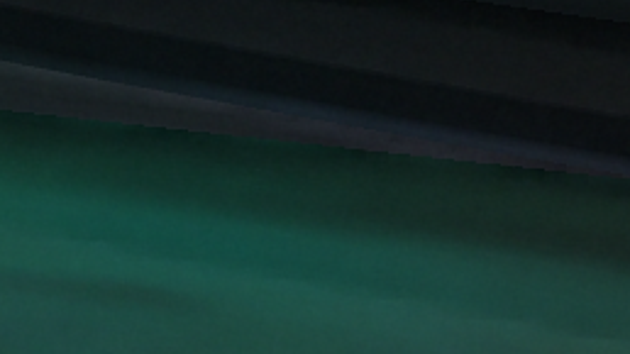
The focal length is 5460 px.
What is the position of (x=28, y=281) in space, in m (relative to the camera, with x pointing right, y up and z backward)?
(-0.042, -0.015, -0.791)

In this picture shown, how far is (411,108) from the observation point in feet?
2.527

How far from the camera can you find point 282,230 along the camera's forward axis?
31.29 inches

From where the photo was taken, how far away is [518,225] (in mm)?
792

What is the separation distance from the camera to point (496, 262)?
78.7 centimetres

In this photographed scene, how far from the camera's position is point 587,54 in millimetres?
767

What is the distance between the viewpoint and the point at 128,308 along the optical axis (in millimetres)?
786

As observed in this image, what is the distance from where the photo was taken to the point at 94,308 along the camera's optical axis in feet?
2.580

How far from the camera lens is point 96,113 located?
79.8cm

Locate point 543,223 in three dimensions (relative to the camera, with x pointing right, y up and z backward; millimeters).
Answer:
(33, -7, -792)

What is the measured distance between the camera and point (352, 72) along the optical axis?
2.523 feet

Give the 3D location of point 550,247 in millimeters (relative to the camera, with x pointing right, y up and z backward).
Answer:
(34, -10, -788)
